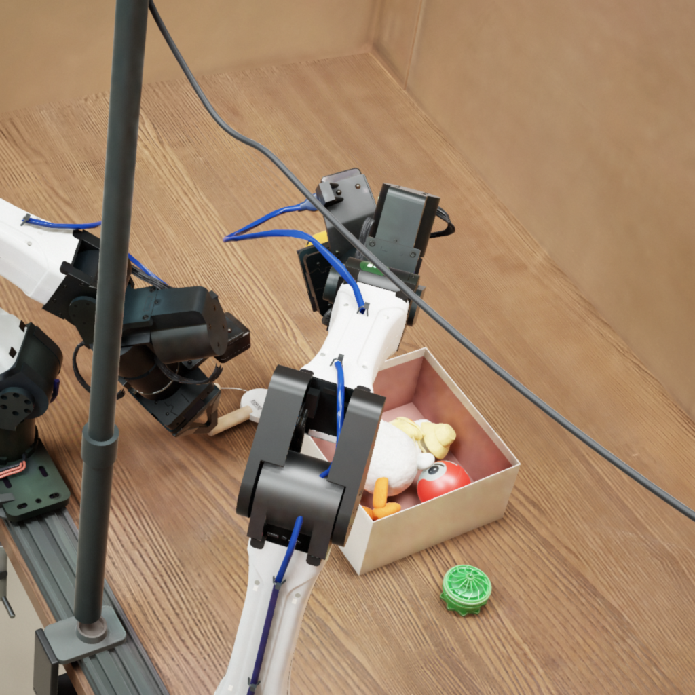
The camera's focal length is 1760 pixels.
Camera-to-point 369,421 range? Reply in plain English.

Depth: 1.37 m.

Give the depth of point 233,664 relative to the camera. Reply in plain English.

Its depth is about 1.46 m.

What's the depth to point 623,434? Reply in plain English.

It's 2.05 m away.

